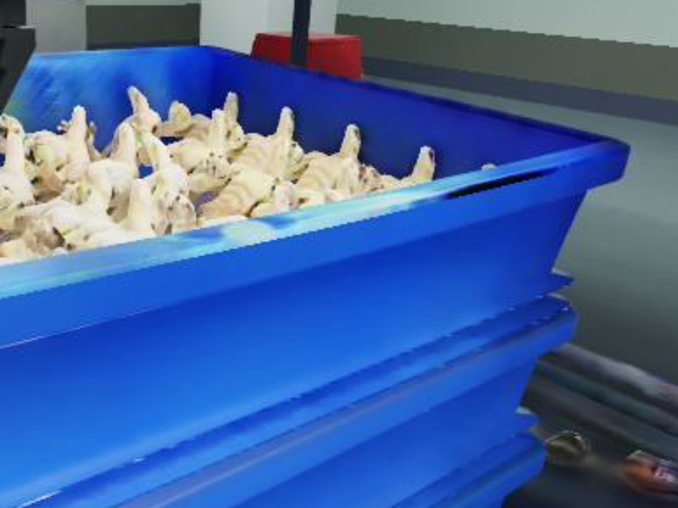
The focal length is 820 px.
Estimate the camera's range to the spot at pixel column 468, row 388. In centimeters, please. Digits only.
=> 55.4
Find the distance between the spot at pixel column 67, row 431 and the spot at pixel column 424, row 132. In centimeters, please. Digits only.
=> 44.1
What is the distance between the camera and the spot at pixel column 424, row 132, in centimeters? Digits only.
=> 70.0
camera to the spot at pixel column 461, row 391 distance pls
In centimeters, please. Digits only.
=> 54.9
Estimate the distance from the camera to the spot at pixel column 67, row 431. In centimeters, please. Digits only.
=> 34.0
